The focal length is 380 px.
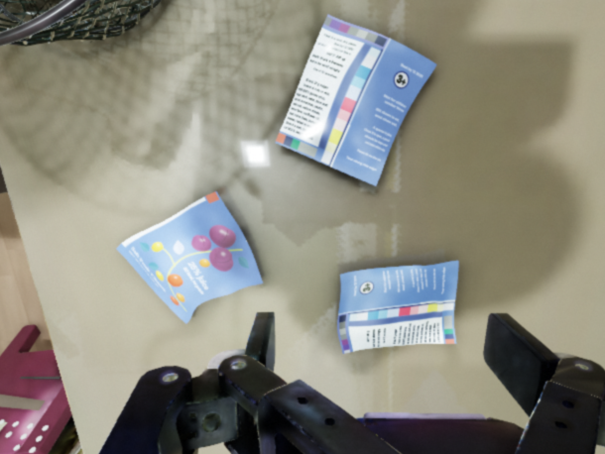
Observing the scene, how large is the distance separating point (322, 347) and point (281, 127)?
15.2cm

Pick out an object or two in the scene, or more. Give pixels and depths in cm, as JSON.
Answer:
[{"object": "packet", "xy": [377, 95], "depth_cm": 22.3}, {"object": "waste basket", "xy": [37, 31], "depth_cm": 12.4}]

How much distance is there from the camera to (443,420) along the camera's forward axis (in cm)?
8.8

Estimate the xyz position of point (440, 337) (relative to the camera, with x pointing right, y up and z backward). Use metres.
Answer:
(0.097, -0.079, -0.261)

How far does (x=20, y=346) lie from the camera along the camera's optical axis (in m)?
1.173

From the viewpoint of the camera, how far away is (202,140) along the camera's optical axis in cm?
23.7

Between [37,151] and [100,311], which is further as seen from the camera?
[100,311]

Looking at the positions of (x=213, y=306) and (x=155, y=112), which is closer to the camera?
(x=155, y=112)

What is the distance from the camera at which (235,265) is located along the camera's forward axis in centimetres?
24.8

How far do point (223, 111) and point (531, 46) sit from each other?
7.03 inches

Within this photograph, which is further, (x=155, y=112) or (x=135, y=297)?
(x=135, y=297)

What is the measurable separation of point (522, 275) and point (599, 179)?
0.241 ft

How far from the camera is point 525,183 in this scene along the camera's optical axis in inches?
9.51

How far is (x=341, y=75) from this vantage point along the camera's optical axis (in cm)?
22.1

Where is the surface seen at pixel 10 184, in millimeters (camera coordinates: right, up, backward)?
(-183, 25, -244)

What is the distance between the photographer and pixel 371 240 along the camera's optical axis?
0.251 m

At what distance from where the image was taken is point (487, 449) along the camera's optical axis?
7.9 cm
